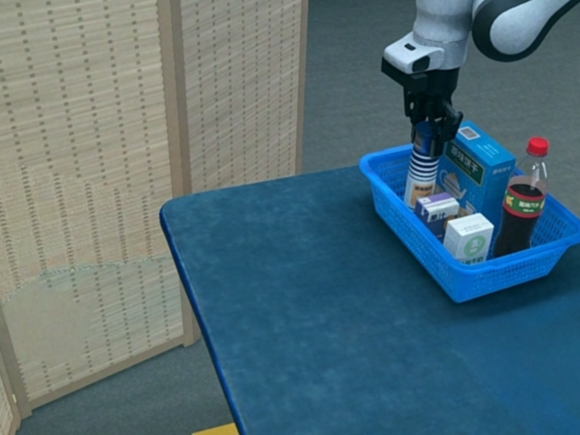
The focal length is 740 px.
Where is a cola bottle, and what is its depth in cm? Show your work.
Position in the image: (521, 188)
Opposite edges: (502, 201), (542, 211)
Size in pixels = √((542 − 502)² + (211 − 201)²) = 41 px
Actual size ≈ 6.4 cm
Depth = focal length × actual size ÷ size in pixels = 740 × 6.4 ÷ 41 = 115.5 cm
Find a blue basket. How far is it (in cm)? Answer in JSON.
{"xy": [574, 234], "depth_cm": 118.4}
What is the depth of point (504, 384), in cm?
105.7
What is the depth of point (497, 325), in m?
1.154
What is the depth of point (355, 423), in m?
0.987
